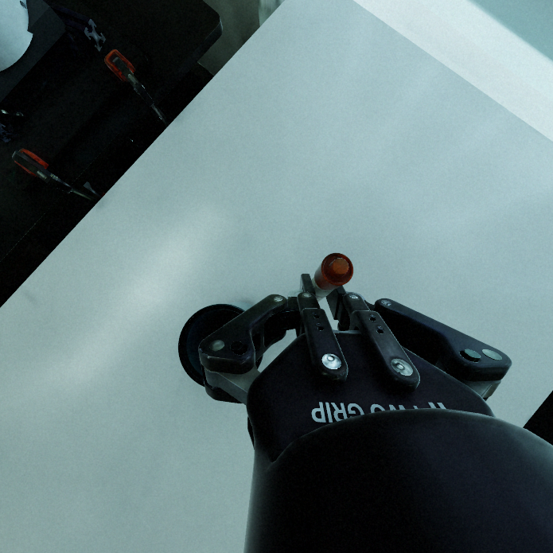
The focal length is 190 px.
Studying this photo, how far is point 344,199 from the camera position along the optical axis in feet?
1.09

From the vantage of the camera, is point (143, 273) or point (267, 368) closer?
point (267, 368)

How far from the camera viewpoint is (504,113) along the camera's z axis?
33.1 cm

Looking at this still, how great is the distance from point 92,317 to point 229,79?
48.3 centimetres

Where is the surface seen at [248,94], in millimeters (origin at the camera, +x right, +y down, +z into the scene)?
(-49, -321, 356)

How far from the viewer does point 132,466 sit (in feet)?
1.05

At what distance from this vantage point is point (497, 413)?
0.30m

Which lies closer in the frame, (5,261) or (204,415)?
(204,415)

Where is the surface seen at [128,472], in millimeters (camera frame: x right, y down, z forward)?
(-247, 330, 319)

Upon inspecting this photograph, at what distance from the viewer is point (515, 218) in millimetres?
317

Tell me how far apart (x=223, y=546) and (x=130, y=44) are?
0.84m

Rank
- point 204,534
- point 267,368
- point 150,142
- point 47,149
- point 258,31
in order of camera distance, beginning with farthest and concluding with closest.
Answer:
point 150,142, point 258,31, point 47,149, point 204,534, point 267,368

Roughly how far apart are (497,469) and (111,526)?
57.1cm

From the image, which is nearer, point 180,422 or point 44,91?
point 180,422

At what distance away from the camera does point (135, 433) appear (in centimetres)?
32.3

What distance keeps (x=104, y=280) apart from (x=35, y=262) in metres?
1.38

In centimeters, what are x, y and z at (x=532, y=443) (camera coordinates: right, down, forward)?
(4.3, 2.8, 3.0)

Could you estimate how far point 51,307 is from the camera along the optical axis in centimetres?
34.6

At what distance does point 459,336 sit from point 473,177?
0.40 metres

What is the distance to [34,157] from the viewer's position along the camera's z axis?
327mm

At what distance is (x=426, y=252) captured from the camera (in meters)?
0.32

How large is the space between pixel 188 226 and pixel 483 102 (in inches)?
21.77

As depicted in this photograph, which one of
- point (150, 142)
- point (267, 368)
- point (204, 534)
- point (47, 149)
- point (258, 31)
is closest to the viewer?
point (267, 368)
